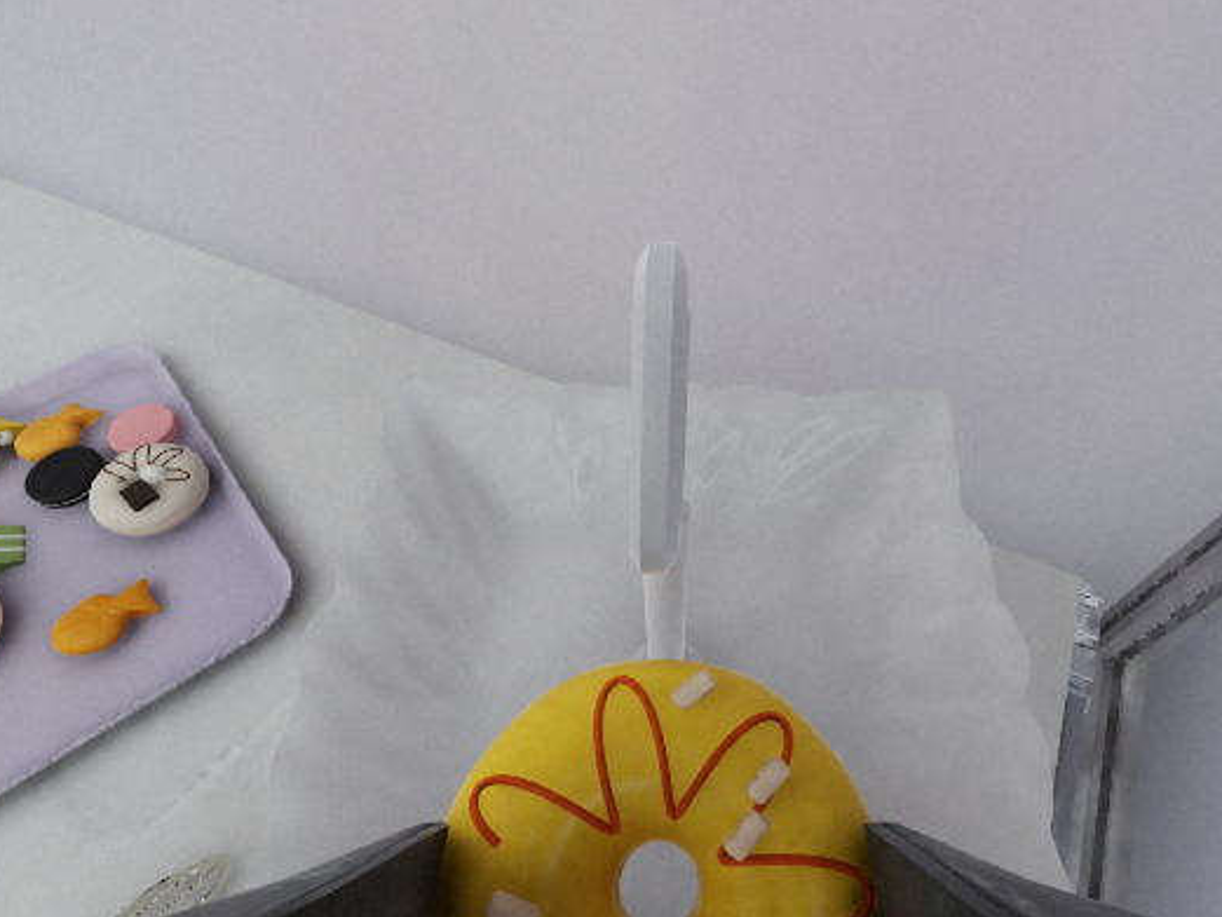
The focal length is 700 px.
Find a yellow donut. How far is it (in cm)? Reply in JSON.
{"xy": [725, 789], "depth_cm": 10.0}
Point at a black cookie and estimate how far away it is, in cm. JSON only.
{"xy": [80, 470], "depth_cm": 47.9}
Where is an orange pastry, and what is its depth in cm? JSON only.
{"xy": [26, 442], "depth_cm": 48.3}
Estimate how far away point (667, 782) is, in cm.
10.0
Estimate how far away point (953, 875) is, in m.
0.072
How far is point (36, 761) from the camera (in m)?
0.381
